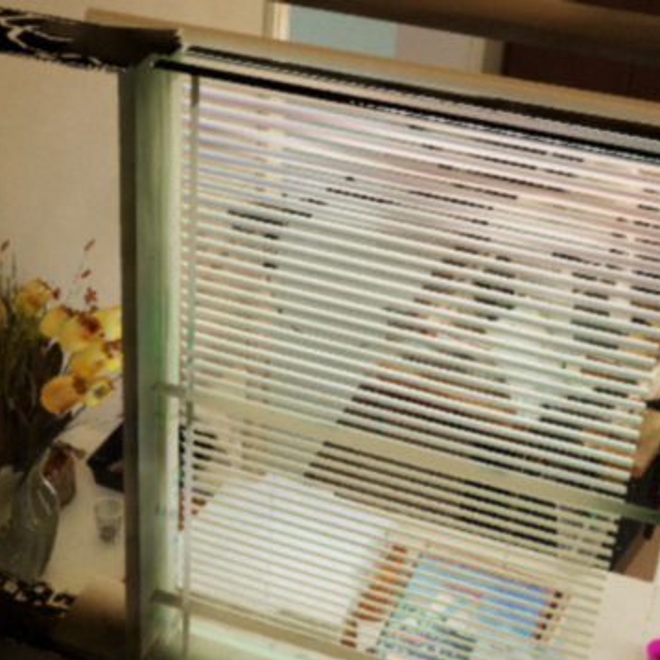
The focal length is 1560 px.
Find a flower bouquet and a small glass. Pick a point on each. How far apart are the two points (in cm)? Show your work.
Flower bouquet: at (28, 391), depth ≈ 219.8 cm
Small glass: at (106, 507), depth ≈ 250.1 cm
Difference across the image ≈ 20.0 cm
Depth difference = 250.1 - 219.8 = 30.3 cm
Distance = √(difference across the image² + depth difference²) = √(20.0² + 30.3²) = 36.3 cm
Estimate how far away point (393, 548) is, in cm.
241.6
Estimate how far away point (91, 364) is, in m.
2.135
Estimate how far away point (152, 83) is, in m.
1.719
